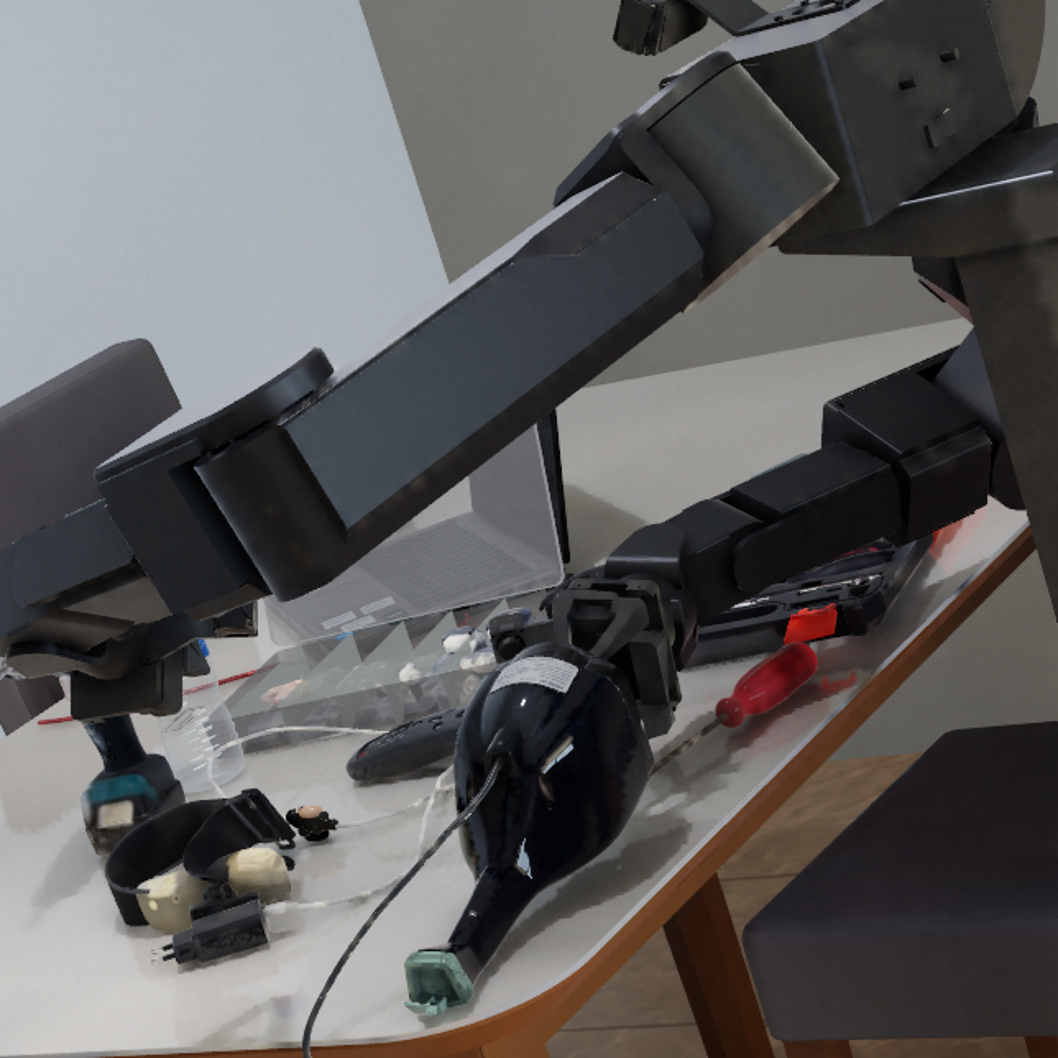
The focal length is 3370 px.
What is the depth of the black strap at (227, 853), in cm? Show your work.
True size ≈ 14.8 cm
Edges: (110, 888), (295, 834)
Size in the image = sqrt((295 - 110)^2 + (888 - 834)^2) = 193 px
Depth = focal length * true size / size in the image = 3370 * 14.8 / 193 = 258.4 cm
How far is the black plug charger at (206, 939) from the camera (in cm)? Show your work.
True size ≈ 6.8 cm
Edges: (172, 951), (265, 920)
Size in the image = sqrt((265 - 172)^2 + (951 - 920)^2) = 98 px
Depth = focal length * true size / size in the image = 3370 * 6.8 / 98 = 233.8 cm
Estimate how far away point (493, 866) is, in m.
2.18
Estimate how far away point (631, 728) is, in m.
2.24
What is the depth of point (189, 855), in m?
2.39
